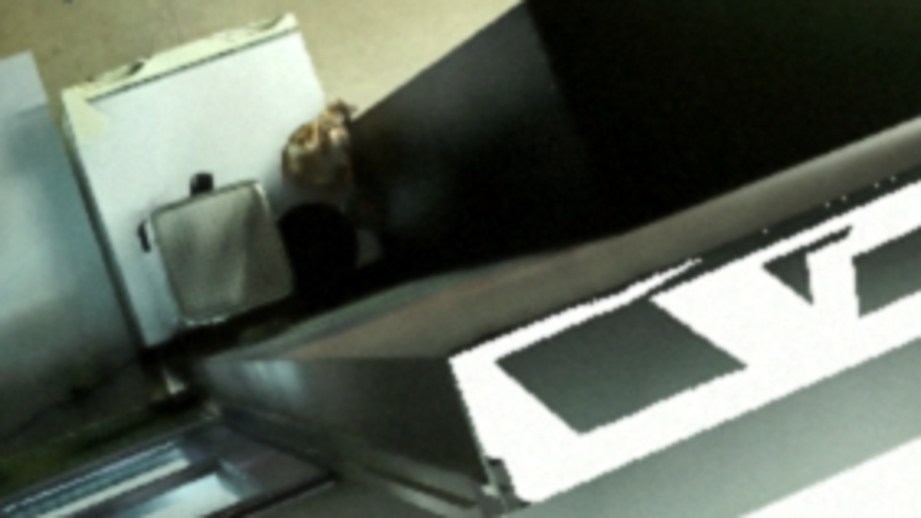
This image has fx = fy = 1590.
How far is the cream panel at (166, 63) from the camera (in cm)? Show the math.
Actual span ≈ 44.5 cm
Opposite edges: (77, 94), (294, 19)
Apparent span = √((294 - 77)² + (94 - 19)²) = 230 px
Depth = focal length × actual span / apparent span = 1590 × 44.5 / 230 = 307.6 cm
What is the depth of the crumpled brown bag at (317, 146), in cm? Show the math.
Actual span ≈ 13.8 cm
Opposite edges: (314, 182), (321, 111)
Apparent span = √((321 - 314)² + (182 - 111)²) = 71 px
Depth = focal length × actual span / apparent span = 1590 × 13.8 / 71 = 309.0 cm
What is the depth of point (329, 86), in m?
3.96
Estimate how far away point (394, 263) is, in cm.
308.1
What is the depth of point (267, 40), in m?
3.11
